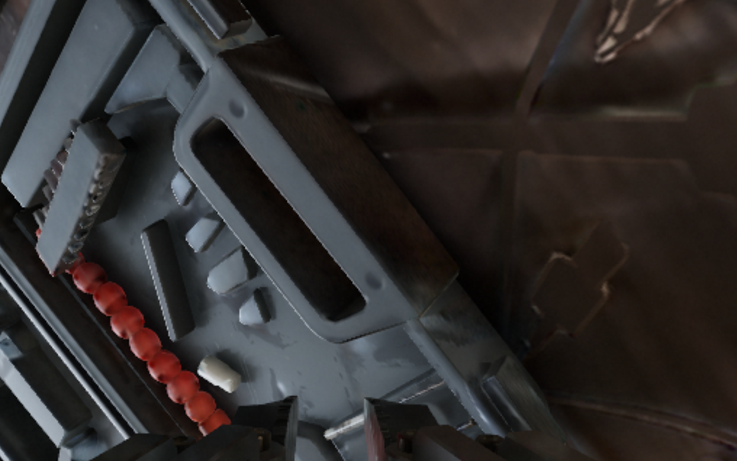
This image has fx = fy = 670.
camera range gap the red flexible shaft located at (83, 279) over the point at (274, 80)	8.9 cm
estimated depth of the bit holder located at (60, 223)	25.2 cm
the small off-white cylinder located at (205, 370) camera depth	27.3 cm
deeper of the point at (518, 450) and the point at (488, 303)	the point at (488, 303)
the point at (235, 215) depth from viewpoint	20.4 cm
